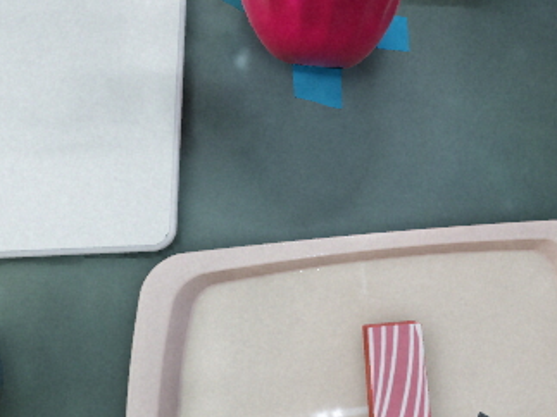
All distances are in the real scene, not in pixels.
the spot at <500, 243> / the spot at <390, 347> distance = 0.077 m
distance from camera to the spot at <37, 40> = 0.215 m
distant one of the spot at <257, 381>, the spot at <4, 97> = The spot at <4, 97>
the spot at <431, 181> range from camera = 0.201 m
